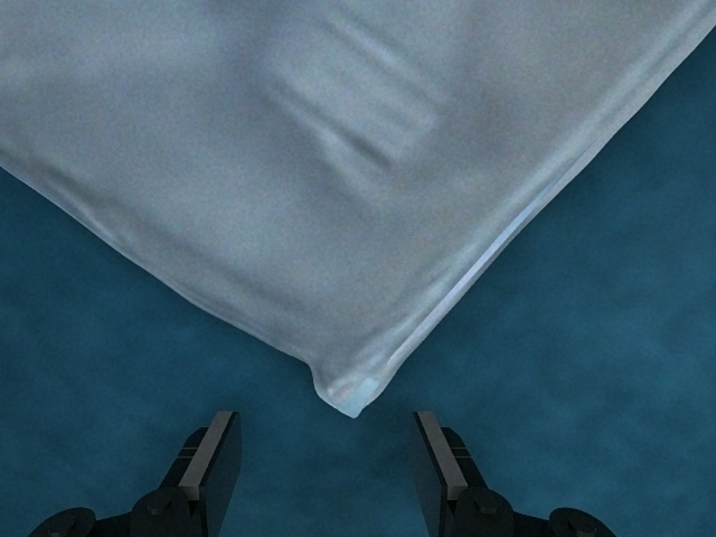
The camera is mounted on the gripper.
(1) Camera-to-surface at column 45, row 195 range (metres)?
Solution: The camera is 0.118 m from the surface at column 45, row 195.
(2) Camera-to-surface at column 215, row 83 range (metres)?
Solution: The camera is 0.105 m from the surface at column 215, row 83.
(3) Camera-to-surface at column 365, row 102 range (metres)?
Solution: The camera is 0.106 m from the surface at column 365, row 102.
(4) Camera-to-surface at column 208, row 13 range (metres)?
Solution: The camera is 0.101 m from the surface at column 208, row 13.
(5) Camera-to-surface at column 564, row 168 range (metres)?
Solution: The camera is 0.127 m from the surface at column 564, row 168.
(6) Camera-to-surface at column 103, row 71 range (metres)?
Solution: The camera is 0.100 m from the surface at column 103, row 71.
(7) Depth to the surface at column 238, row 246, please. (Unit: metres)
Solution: Somewhere near 0.114 m.
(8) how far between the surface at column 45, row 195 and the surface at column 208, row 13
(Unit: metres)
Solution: About 0.075 m apart.
